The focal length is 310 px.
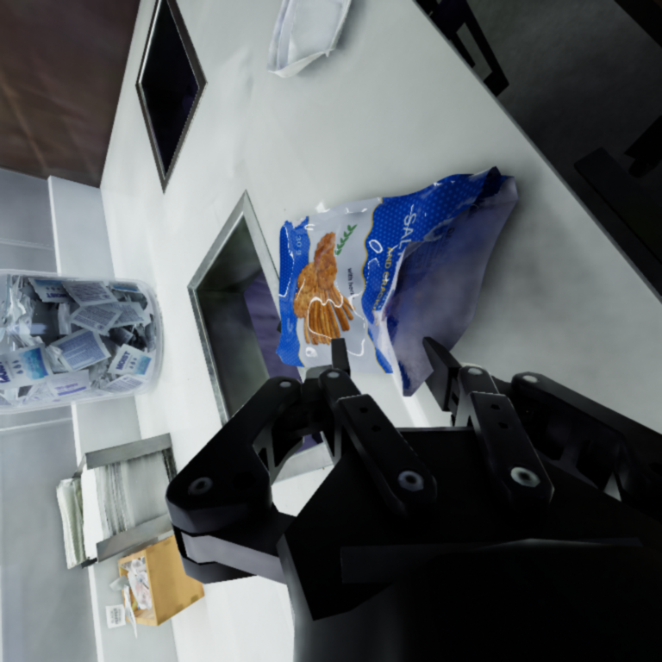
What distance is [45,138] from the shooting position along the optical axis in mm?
703

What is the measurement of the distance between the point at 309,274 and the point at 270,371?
1.584 feet

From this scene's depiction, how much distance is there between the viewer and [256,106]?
0.321m

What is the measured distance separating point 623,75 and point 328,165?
3.245ft

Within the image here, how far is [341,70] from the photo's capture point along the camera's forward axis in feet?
0.786

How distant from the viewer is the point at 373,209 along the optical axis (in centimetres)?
20.4

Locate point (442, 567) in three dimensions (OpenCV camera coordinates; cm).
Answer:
(1.4, 2.9, 3.9)

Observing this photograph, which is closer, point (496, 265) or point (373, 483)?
point (373, 483)

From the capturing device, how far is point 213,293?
1.496 feet

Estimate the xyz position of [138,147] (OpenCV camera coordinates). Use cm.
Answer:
(-37.3, -35.5, 60.4)

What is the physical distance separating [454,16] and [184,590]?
729 mm

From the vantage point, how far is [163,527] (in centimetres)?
44.8

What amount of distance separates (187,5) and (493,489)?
2.133ft

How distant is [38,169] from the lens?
754 millimetres

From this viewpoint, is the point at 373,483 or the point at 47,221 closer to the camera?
the point at 373,483

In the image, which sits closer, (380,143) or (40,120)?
(380,143)

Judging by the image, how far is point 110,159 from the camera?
2.499 ft
